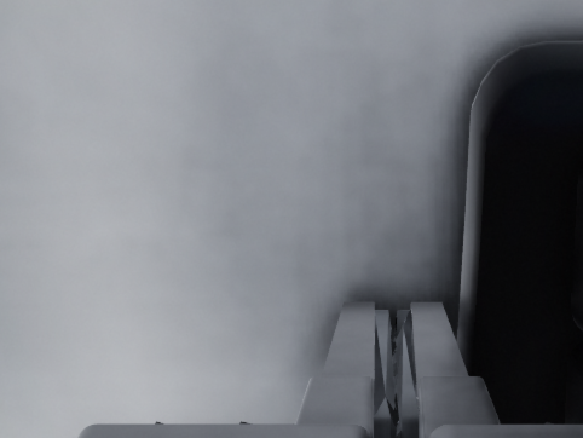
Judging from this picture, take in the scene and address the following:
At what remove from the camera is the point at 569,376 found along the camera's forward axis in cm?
18.5

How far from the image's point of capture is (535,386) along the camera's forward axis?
0.613ft

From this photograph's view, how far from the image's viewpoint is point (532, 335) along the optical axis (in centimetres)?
18.3

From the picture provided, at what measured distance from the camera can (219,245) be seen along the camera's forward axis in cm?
19.1

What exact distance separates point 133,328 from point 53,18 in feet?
0.157

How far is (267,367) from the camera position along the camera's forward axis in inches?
7.93

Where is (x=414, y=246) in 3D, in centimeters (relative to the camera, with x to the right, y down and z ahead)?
(1.7, 0.4, 19.1)

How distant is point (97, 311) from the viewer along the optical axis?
0.643 ft

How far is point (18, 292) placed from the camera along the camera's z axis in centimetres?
19.4

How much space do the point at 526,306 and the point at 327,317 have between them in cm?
3.1

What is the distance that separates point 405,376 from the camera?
170mm

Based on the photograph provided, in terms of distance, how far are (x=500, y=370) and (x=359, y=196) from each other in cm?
3.0

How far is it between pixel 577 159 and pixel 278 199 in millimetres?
42

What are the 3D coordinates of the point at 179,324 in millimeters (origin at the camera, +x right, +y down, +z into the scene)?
(-16, 15, 197)

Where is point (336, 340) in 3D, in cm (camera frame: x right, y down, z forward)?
(0.6, 1.6, 18.1)

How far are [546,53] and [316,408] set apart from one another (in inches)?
2.12

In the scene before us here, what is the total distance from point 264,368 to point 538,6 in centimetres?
6.7

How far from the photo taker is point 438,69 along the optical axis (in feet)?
0.582
